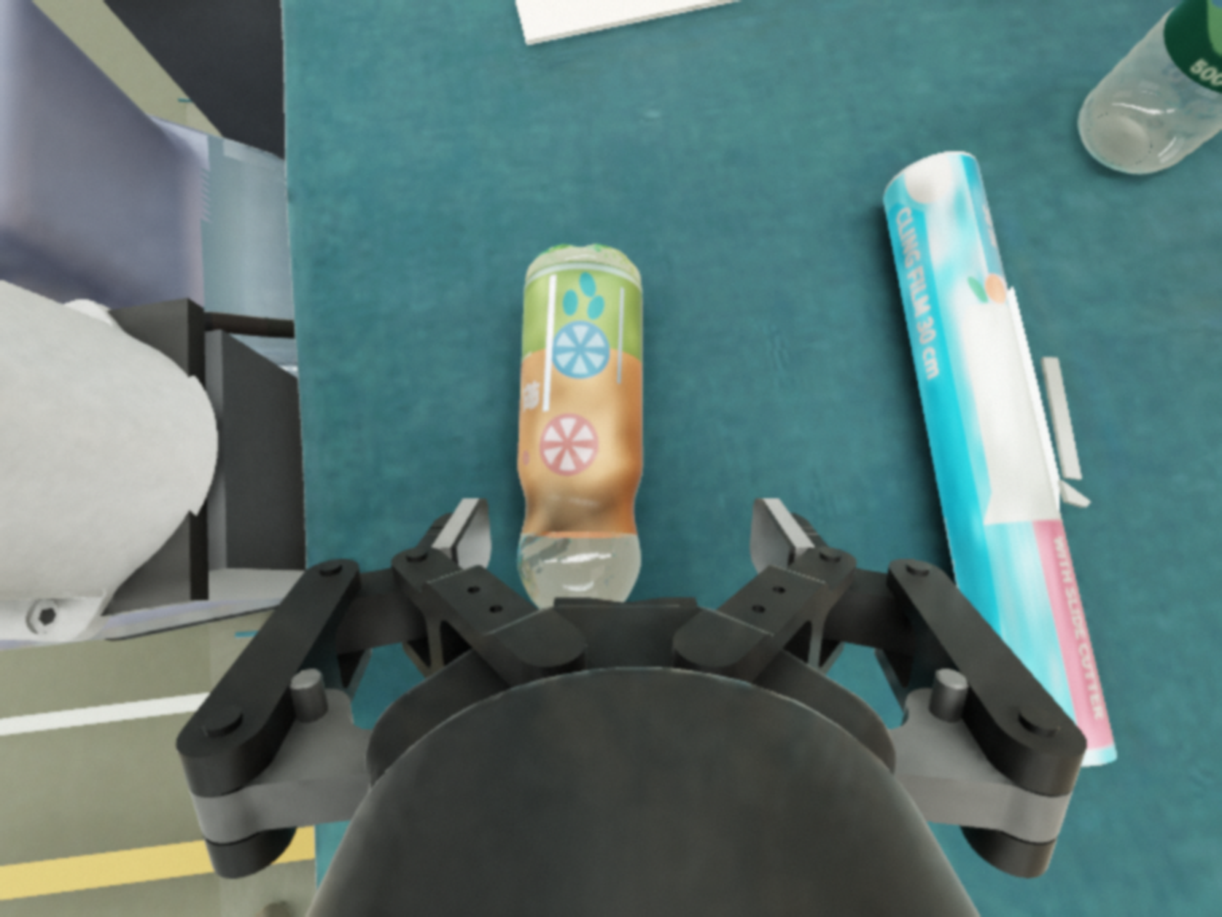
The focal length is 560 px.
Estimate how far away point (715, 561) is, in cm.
29.8
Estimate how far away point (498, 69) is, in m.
0.366
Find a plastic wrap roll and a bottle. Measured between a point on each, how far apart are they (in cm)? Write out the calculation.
Plastic wrap roll: pixel (1025, 534), depth ≈ 25.2 cm
Bottle: pixel (592, 546), depth ≈ 24.3 cm
Gap across the image ≈ 19.4 cm
Depth gap = 25.2 − 24.3 = 0.9 cm
Straight-line distance = √(gap across the image² + depth gap²) = √(19.4² + 0.9²) = 19.4 cm
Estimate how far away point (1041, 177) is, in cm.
34.5
